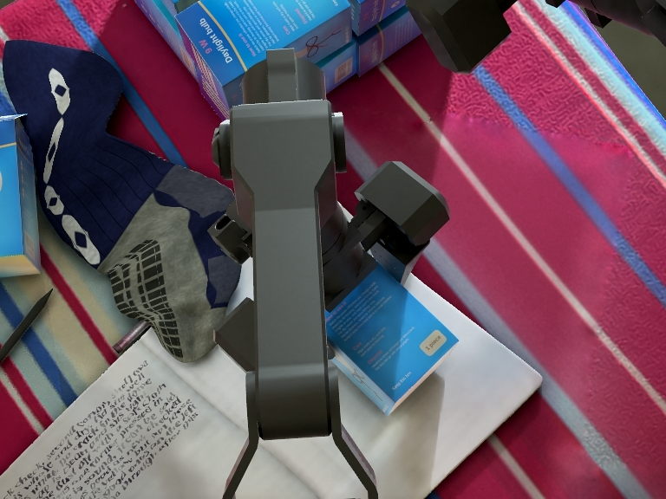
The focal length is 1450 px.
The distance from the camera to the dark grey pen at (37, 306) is 115.3 cm.
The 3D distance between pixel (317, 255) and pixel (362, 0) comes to 32.1 cm.
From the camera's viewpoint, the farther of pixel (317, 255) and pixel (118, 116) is pixel (118, 116).
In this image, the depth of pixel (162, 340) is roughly 113.5 cm.
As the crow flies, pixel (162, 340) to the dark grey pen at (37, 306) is 10.6 cm.
